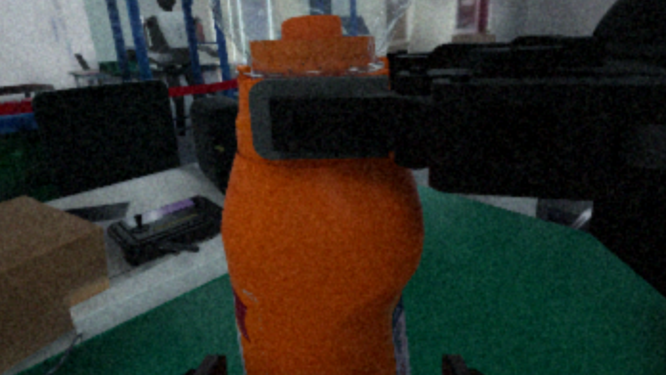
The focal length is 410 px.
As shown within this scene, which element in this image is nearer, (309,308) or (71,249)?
(309,308)

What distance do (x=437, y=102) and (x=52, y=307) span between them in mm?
617

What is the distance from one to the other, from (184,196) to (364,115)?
980 millimetres

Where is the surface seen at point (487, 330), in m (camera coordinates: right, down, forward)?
(0.195, 0.176, 0.516)

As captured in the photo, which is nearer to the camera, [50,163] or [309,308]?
[309,308]

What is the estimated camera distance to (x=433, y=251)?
693 millimetres

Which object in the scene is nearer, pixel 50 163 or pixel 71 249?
pixel 71 249

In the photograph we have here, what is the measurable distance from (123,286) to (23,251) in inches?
5.17

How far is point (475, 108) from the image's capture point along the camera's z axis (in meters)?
0.083

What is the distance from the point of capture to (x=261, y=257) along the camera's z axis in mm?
122

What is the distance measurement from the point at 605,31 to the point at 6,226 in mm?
707

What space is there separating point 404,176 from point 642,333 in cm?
53.9

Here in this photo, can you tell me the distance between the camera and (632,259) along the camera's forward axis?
172 millimetres

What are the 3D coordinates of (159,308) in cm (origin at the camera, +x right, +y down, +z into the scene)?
(-23.7, 16.5, 58.8)

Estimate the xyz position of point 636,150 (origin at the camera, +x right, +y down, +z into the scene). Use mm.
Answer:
(61, -8, 79)

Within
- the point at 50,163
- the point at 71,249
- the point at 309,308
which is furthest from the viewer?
the point at 50,163

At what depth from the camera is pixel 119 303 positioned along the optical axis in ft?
1.881

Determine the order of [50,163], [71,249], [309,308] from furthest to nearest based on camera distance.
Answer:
1. [50,163]
2. [71,249]
3. [309,308]

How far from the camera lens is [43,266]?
1.694 ft

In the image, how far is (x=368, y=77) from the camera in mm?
107

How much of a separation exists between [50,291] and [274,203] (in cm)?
54.7

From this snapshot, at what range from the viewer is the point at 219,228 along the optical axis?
31.84 inches

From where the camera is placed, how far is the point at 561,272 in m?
0.619
